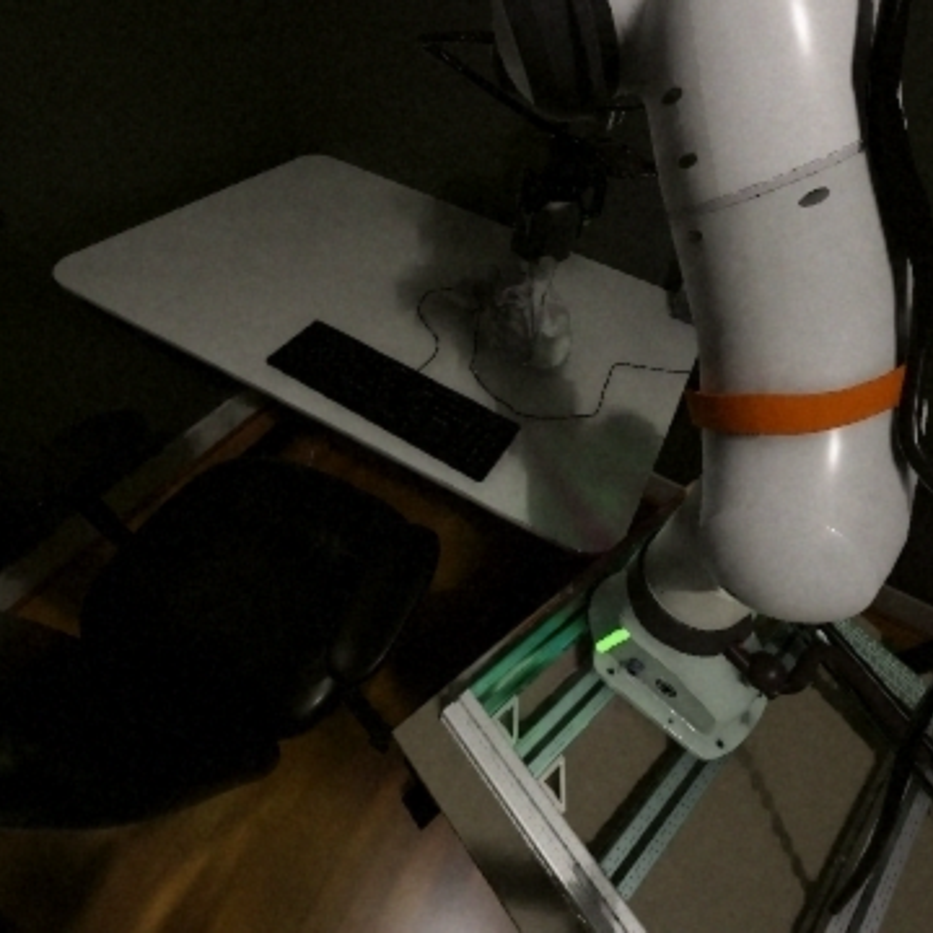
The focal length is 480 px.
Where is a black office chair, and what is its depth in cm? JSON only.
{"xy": [164, 724], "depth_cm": 46.0}
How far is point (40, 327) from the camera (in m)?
1.02
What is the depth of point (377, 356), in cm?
88.4
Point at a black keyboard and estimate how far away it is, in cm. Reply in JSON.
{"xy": [309, 353], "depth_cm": 87.1}
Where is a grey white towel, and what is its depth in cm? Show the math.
Location: (527, 325)
Edge pixels: (501, 264), (515, 367)
Span in the image = √((515 - 501)² + (367 - 264)²) = 104 px
Real span ≈ 21.9 cm
Depth = focal length · real span / span in the image = 480 · 21.9 / 104 = 101.1 cm
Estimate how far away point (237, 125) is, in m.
1.20
